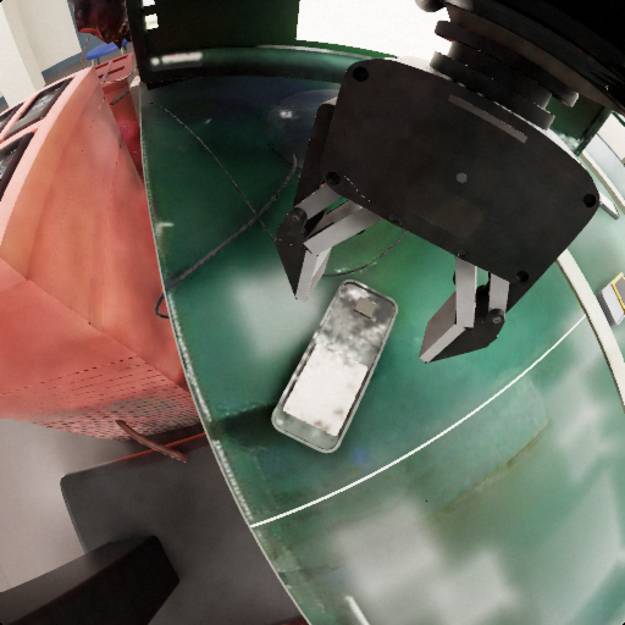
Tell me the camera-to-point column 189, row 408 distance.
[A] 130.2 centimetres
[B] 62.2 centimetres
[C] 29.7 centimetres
B
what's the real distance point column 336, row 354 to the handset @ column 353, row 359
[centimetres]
1.3 centimetres
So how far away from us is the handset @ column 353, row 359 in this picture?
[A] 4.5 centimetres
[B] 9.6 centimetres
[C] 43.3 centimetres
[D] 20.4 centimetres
D
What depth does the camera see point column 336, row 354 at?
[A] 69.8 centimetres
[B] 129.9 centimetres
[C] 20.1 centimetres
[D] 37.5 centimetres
C
